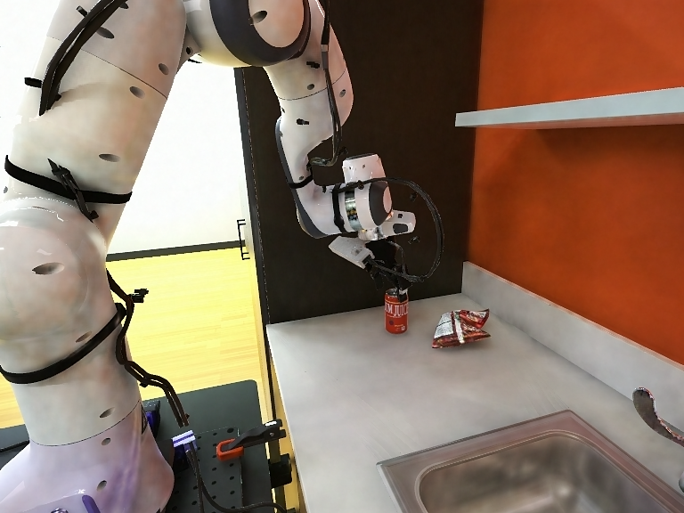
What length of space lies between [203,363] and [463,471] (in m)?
2.151

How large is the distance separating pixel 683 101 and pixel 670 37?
28.3cm

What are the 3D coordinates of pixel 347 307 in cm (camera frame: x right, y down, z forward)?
(1.7, 14.6, 108.3)

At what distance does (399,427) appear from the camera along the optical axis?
25.42 inches

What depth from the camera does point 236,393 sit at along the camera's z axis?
2.533 ft

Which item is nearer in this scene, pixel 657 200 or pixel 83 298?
pixel 83 298

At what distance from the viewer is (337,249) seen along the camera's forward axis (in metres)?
0.837

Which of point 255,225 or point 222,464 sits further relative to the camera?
point 255,225

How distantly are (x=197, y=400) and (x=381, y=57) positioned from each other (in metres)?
0.874

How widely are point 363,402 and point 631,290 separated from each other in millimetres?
524

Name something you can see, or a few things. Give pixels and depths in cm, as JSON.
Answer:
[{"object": "faucet handle", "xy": [643, 404], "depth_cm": 55.3}]

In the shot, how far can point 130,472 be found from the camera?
1.439 ft

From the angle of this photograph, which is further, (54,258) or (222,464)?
(222,464)

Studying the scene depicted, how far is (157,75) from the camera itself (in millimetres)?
364

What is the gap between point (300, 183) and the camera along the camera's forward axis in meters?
0.672

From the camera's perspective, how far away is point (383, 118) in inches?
37.92

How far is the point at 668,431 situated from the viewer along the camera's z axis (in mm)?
530

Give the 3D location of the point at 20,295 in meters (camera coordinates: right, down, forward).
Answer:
(-0.238, 0.029, 0.282)
